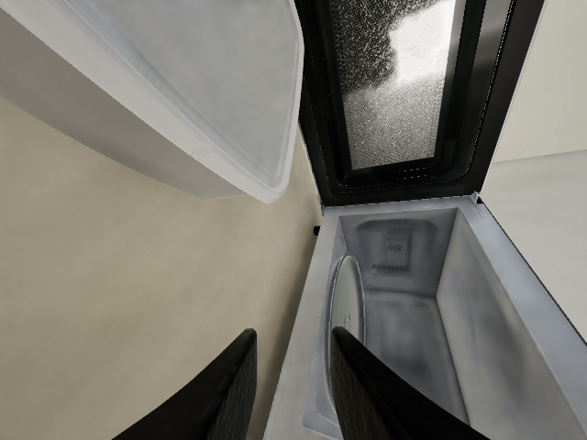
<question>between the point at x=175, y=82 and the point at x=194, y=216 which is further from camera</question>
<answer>the point at x=194, y=216</answer>
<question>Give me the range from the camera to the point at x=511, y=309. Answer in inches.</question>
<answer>approx. 6.7 inches</answer>
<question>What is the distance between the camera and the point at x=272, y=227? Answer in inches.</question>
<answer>approx. 9.2 inches</answer>
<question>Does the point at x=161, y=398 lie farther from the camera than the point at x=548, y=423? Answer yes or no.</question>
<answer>no</answer>
